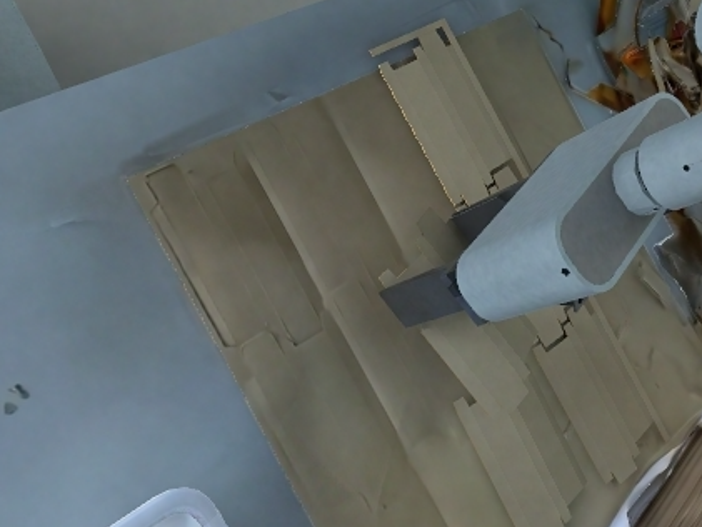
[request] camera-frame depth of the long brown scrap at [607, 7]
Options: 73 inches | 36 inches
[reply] 36 inches
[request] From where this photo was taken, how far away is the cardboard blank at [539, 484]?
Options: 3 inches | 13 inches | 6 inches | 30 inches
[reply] 30 inches
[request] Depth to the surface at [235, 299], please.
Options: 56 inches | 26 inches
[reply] 26 inches
